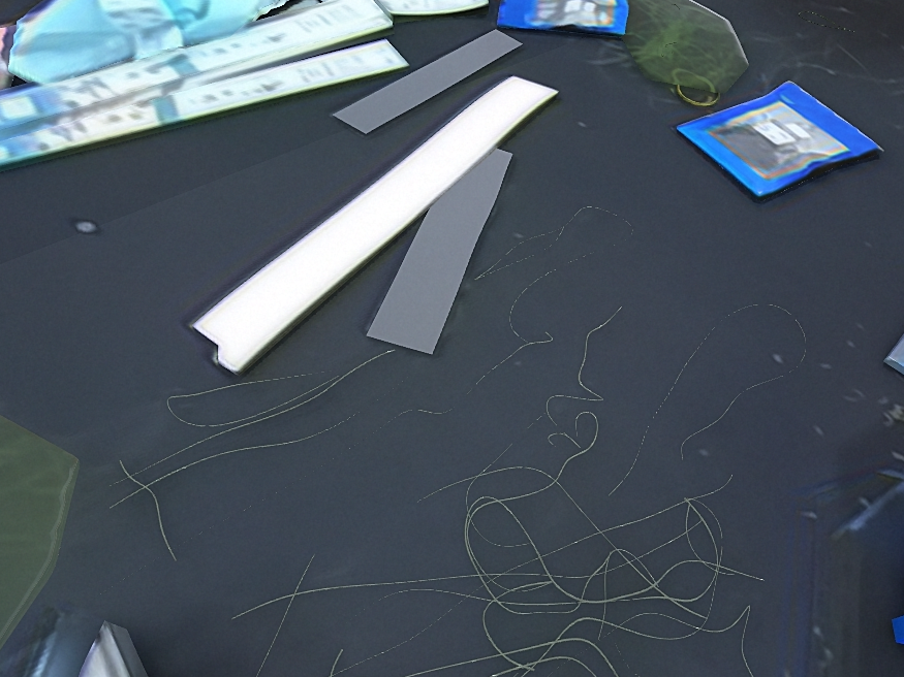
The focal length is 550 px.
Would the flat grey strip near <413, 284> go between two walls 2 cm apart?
no
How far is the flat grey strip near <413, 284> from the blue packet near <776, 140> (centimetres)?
The estimated distance from the blue packet near <776, 140> to the flat grey strip near <413, 284> is 32.1 cm.
